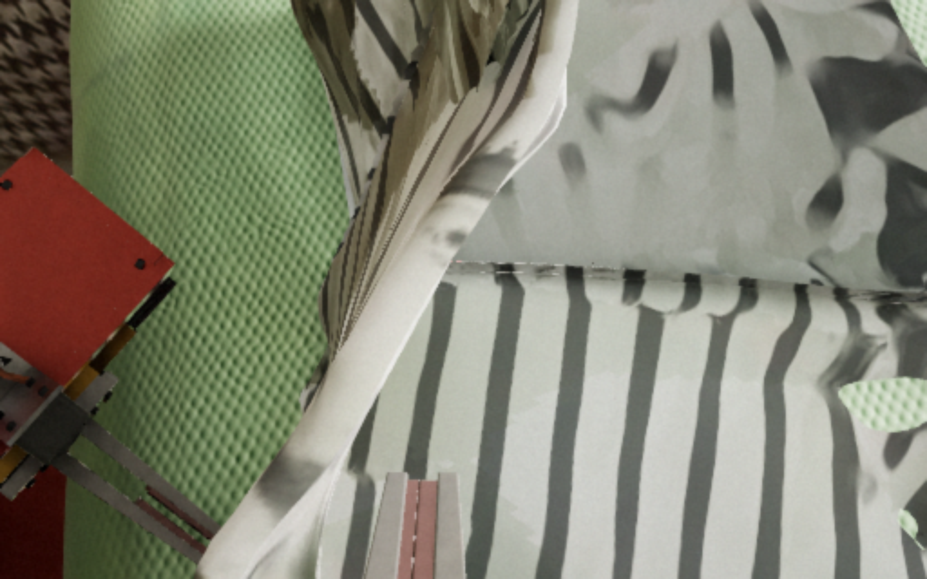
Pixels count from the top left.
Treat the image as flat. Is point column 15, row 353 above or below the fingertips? above
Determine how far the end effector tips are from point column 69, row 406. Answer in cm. 23.4 centimetres
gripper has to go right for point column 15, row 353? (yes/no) no
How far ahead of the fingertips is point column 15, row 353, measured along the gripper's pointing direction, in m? 0.201 metres
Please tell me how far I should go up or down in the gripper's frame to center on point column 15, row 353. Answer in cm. down 5.9 centimetres
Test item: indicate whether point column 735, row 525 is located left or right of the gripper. right
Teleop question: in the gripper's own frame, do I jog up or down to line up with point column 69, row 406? down
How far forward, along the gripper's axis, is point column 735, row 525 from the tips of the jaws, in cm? 20.8 centimetres
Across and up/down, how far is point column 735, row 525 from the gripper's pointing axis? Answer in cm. right 12.4 centimetres; down 14.3 centimetres
